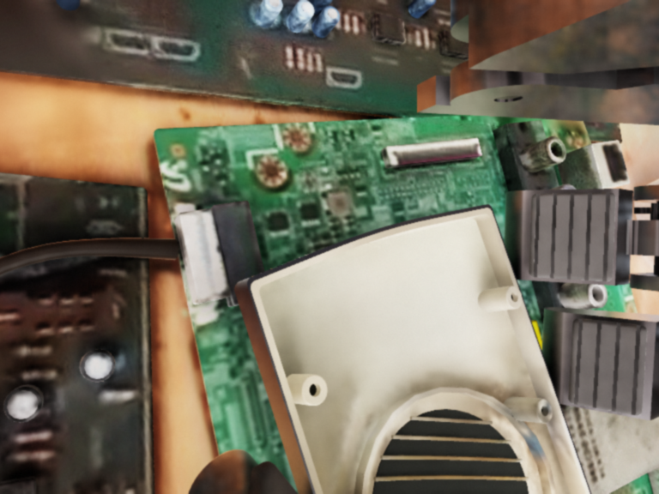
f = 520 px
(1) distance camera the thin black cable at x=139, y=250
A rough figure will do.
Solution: 0.11 m
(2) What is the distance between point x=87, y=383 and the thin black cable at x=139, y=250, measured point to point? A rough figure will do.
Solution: 0.03 m
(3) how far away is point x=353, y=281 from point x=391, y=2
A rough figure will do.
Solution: 0.10 m
